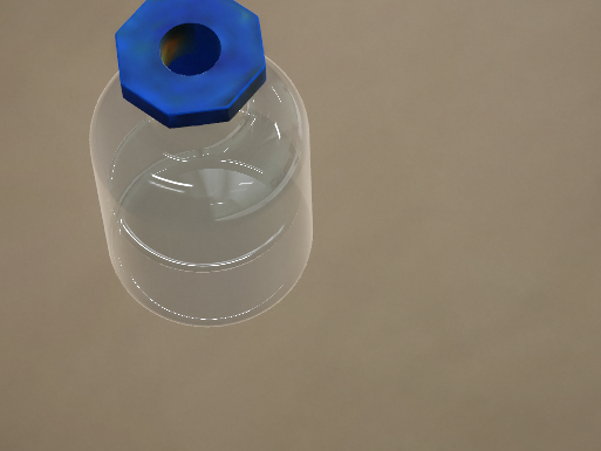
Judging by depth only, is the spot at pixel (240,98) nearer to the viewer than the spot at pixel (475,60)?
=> yes
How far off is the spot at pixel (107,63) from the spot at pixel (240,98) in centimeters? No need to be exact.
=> around 13 cm
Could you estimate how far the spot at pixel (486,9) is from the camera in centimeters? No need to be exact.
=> around 72 cm
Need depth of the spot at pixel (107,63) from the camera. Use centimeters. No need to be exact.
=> around 72 cm
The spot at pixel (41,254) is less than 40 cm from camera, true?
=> no
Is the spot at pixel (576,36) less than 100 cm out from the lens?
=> yes
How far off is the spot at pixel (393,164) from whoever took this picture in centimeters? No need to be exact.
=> around 70 cm
